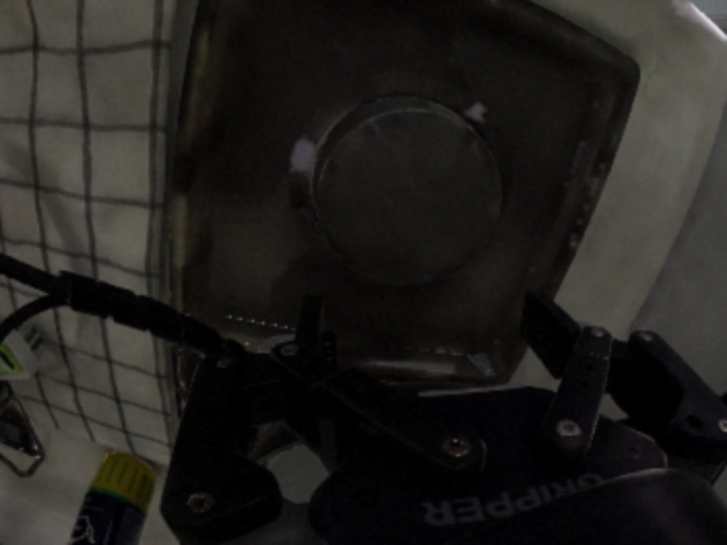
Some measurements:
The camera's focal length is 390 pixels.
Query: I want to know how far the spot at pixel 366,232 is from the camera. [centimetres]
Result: roughly 18 centimetres
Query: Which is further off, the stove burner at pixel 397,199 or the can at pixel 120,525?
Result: the can
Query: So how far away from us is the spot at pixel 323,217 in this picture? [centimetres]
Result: roughly 18 centimetres
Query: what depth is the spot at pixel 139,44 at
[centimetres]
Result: roughly 13 centimetres
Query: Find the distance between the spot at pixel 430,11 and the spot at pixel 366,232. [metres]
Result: roughly 0.11 metres
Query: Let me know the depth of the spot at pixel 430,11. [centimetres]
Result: roughly 16 centimetres
